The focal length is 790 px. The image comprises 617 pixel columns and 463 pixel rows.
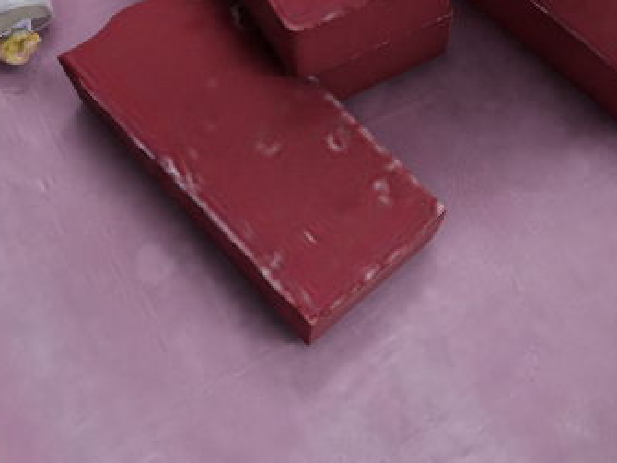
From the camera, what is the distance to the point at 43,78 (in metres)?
0.579

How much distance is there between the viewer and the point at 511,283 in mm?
523

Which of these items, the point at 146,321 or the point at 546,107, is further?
the point at 546,107

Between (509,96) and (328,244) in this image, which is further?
(509,96)

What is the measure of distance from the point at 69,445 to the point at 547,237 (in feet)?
1.102

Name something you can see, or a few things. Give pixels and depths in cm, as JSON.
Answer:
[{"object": "red brick", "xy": [584, 21], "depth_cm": 54.1}]

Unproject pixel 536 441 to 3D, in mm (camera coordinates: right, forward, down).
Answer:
(144, 484, 133)

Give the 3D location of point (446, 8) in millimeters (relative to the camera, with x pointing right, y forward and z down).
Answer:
(94, 536, -151)

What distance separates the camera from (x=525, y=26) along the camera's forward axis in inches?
22.47

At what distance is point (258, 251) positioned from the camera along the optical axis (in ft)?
1.557

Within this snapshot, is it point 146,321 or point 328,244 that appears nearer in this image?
point 328,244

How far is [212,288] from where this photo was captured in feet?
1.713

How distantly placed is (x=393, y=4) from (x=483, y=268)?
0.592ft

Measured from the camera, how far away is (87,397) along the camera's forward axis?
0.497m

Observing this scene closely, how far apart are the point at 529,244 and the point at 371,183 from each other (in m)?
0.127

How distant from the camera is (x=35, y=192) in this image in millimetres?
547

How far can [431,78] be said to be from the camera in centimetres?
58.1

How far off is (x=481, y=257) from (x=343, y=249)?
0.365 ft
